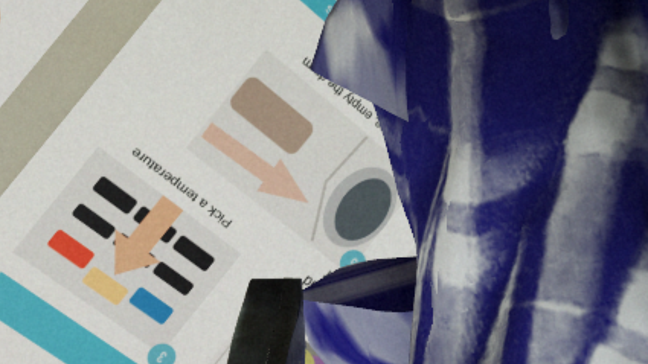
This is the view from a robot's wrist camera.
Q: From this vantage point, how far off is pixel x=22, y=102?
a. 48 inches
b. 13 inches
c. 25 inches
A: c. 25 inches
Q: From this vantage point, how far off is pixel x=510, y=136?
a. 15 inches
b. 7 inches
A: b. 7 inches
Q: From this vantage point, how far off is pixel x=410, y=282?
a. 9 inches
b. 6 inches
A: a. 9 inches
Q: From this vantage point, how far off is pixel x=497, y=84?
a. 3 inches
b. 7 inches
A: b. 7 inches
